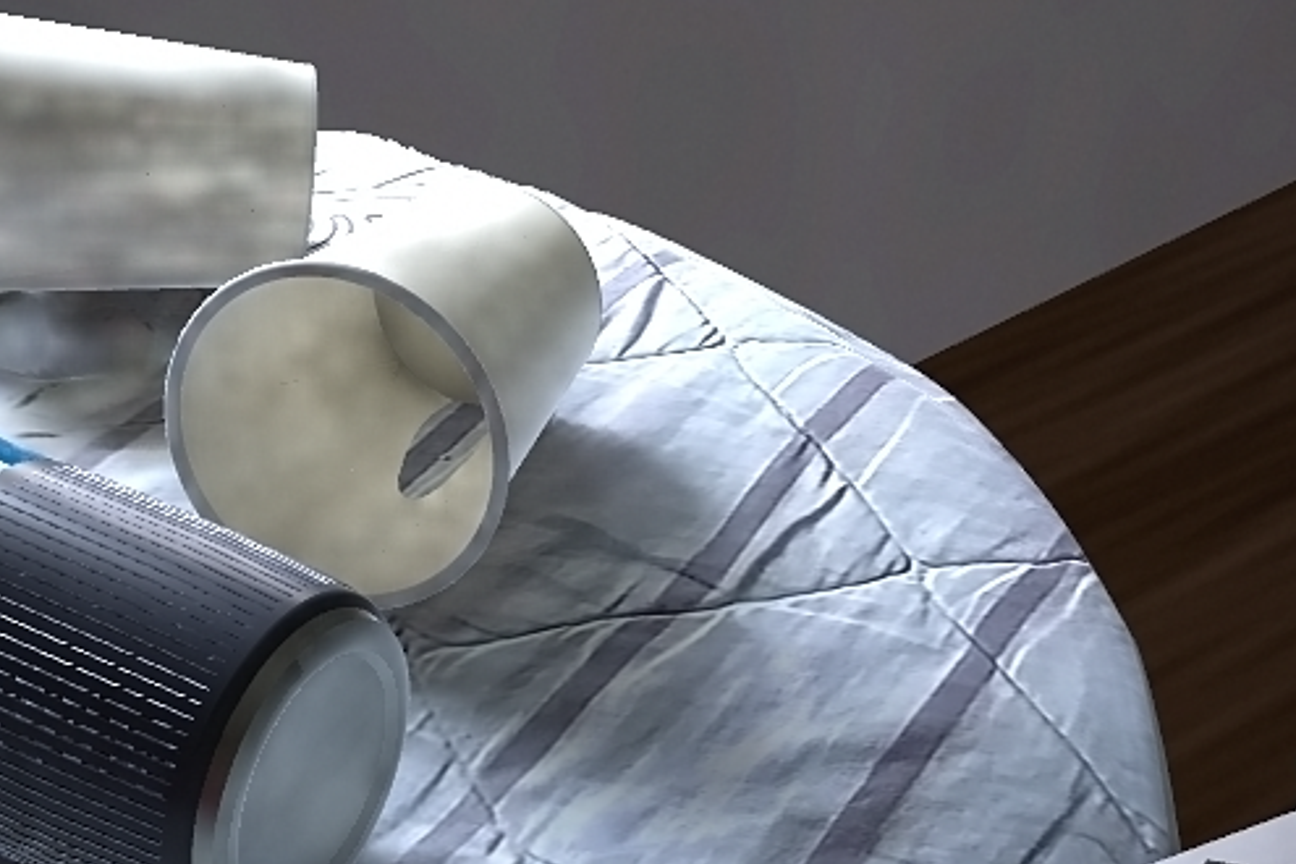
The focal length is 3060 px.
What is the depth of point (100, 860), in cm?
48.4
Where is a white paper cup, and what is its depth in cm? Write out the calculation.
Position in the image: (511, 291)
Endpoints: (230, 282), (530, 444)
Apparent size = √((530 − 230)² + (444 − 282)²) = 341 px
Actual size ≈ 6.7 cm
Distance = focal length × actual size / apparent size = 3060 × 6.7 / 341 = 60.1 cm
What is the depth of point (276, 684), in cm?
47.7
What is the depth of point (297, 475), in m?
0.623
